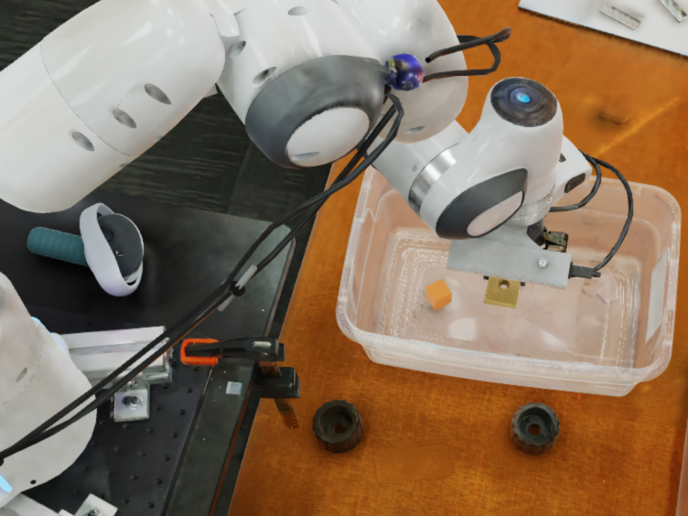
The black hollow cylinder seen at <329, 421> lies at a distance from the hand controller seen at <110, 231> of about 0.4 m.
Looking through the camera, the black hollow cylinder seen at <329, 421> is about 1.8 m away.
